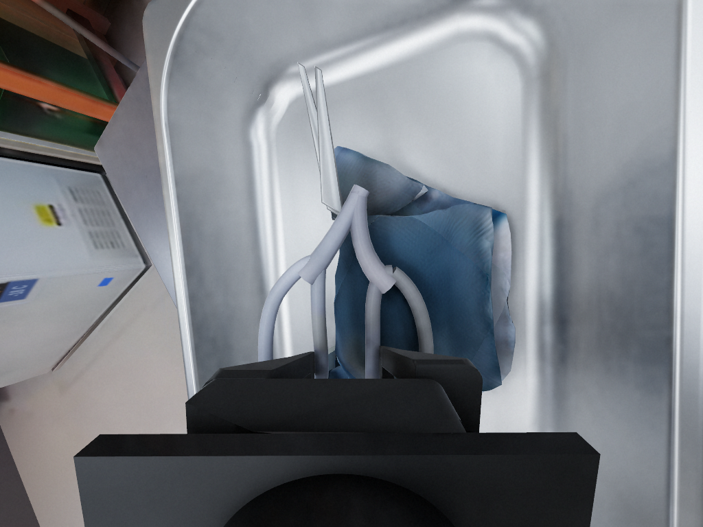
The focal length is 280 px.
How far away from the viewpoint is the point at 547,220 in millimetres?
163

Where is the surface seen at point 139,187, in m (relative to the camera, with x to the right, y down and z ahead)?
(-0.237, -0.085, 0.312)

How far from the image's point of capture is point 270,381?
80 millimetres

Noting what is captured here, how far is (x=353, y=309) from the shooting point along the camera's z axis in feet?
0.60

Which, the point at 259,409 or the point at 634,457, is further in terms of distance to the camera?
the point at 634,457

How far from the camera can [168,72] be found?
17.8 cm

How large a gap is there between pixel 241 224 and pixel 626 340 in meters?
0.24

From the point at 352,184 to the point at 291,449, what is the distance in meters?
0.15

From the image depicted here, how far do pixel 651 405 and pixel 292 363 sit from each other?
5.40 inches

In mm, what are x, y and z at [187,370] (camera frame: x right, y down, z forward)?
(-116, 75, 197)

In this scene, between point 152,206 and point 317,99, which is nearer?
point 317,99

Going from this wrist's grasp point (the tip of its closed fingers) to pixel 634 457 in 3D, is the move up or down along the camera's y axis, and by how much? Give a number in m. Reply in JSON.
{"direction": "down", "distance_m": 0.025}

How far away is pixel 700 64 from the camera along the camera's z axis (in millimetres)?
86

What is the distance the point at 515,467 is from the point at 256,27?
25.1cm

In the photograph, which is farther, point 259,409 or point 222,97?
point 222,97

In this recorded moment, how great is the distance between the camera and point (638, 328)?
0.11m

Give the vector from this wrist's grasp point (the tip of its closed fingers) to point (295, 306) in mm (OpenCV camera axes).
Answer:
(-46, -18, 85)

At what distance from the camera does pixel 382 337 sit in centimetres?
17.2

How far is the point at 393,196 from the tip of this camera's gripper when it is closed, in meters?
0.10

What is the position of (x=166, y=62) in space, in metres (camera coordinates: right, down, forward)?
(-0.116, -0.127, 0.175)

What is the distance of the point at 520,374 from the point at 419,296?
95 mm

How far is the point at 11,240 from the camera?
3.918ft

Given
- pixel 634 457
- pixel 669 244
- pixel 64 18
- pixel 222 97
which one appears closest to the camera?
pixel 669 244

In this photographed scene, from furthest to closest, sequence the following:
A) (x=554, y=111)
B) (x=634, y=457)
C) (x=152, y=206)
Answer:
1. (x=152, y=206)
2. (x=554, y=111)
3. (x=634, y=457)

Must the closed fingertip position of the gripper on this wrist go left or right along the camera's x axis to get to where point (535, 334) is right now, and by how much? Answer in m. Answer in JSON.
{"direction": "right", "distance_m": 0.117}

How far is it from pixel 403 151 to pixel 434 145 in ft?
0.07

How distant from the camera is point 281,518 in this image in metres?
0.05
